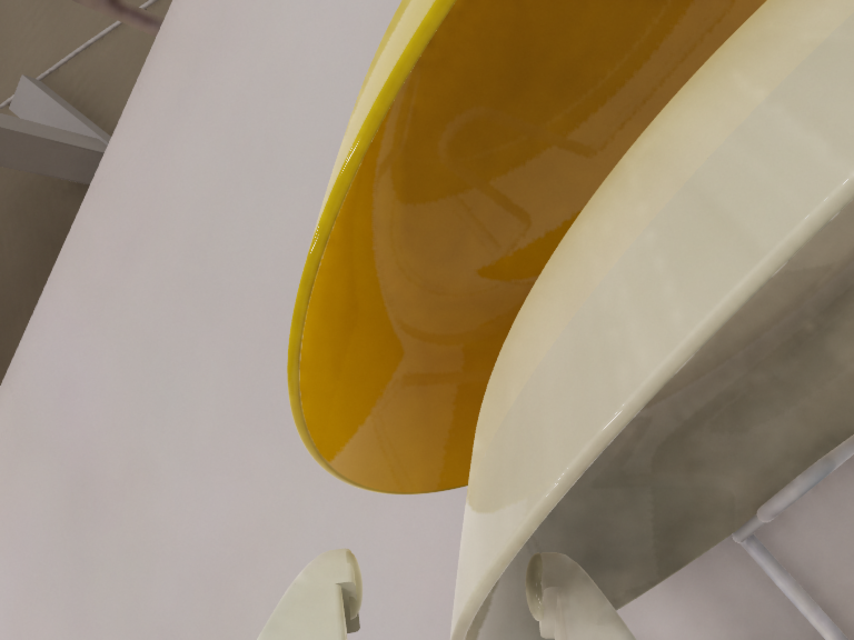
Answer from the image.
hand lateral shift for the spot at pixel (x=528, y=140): 2 centimeters to the right
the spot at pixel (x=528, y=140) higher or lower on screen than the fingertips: higher
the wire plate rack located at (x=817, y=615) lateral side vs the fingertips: right
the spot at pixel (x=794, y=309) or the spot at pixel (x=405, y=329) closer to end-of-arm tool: the spot at pixel (x=405, y=329)
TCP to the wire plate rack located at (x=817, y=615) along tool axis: 5 centimeters
